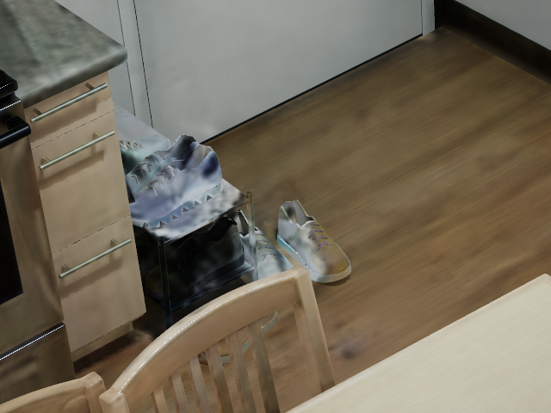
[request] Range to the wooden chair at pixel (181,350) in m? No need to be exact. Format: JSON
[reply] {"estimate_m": 3.2}
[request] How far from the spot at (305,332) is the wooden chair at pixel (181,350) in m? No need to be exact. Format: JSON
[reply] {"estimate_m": 0.3}
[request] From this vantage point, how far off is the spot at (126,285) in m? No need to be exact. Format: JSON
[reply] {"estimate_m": 4.4}
